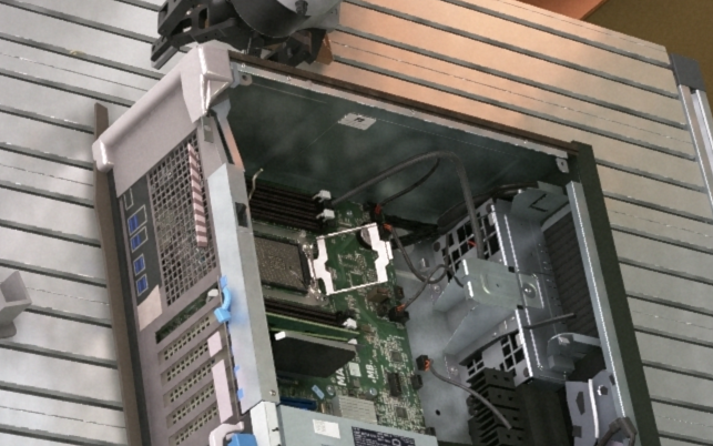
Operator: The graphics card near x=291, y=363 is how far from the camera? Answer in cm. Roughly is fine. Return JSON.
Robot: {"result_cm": 249}
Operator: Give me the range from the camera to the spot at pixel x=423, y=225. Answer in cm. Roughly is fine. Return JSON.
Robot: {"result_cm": 276}
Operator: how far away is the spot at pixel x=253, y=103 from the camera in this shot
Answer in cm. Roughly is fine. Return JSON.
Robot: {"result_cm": 255}
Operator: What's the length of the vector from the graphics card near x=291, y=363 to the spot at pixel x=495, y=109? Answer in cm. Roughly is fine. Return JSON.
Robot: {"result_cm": 55}
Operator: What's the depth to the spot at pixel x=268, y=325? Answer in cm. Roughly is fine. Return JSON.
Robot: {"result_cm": 245}
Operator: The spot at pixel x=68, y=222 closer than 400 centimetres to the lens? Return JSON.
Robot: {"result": true}
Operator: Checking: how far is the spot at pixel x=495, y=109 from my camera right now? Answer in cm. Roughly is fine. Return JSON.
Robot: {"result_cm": 296}
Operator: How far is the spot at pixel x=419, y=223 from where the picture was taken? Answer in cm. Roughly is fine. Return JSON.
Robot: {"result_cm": 276}
